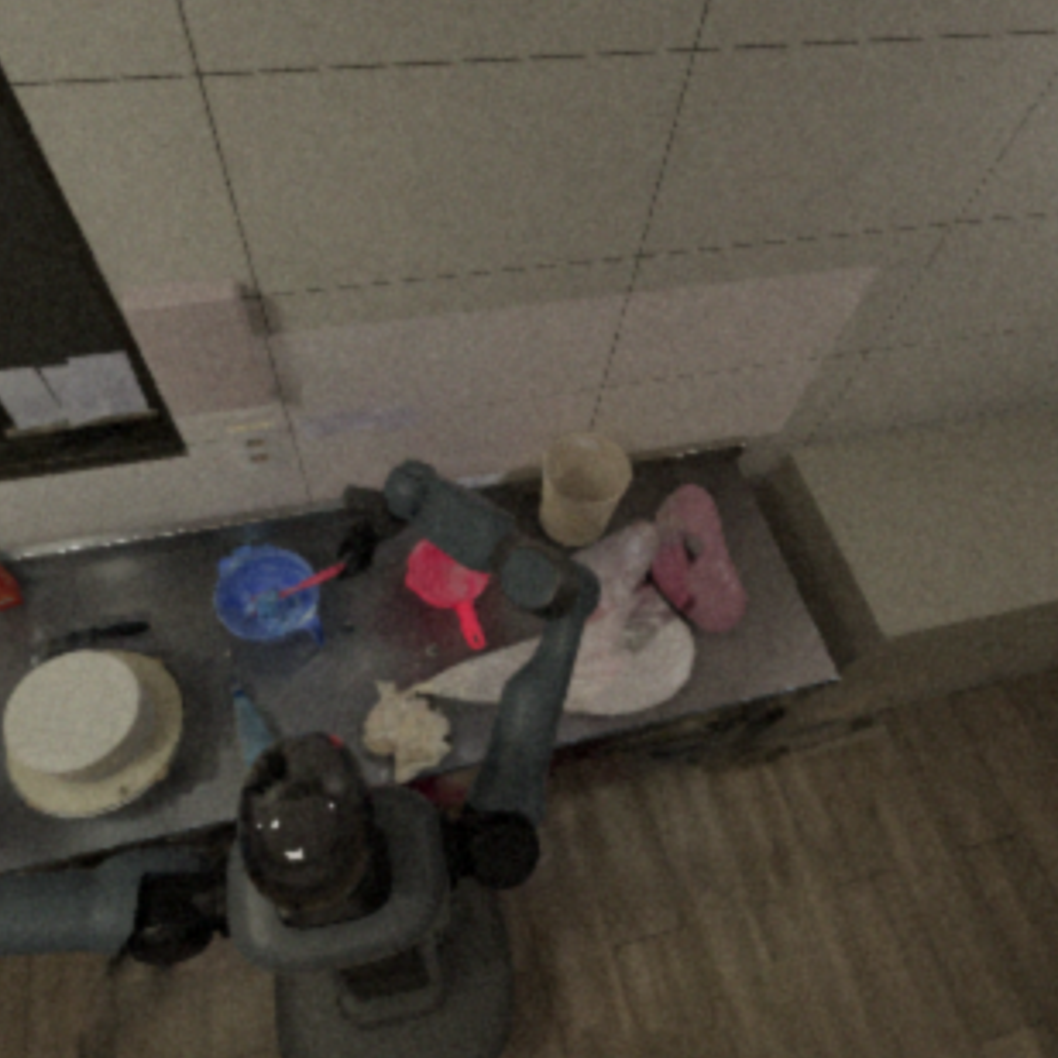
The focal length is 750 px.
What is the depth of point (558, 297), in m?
1.276
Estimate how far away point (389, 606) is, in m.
1.589
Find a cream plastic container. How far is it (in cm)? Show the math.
Position in the image: (578, 479)
Edge pixels: (582, 545), (589, 433)
Apparent size = √((589 − 582)² + (545 − 433)²) = 112 px
Real size ≈ 24.4 cm
Depth = focal length × real size ÷ apparent size = 750 × 24.4 ÷ 112 = 163.4 cm
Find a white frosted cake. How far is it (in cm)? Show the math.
Position in the image: (104, 705)
Edge pixels: (17, 684), (144, 747)
Apparent size = √((144 − 17)² + (747 − 684)²) = 142 px
Real size ≈ 22.2 cm
Depth = focal length × real size ÷ apparent size = 750 × 22.2 ÷ 142 = 117.3 cm
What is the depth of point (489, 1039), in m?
1.718
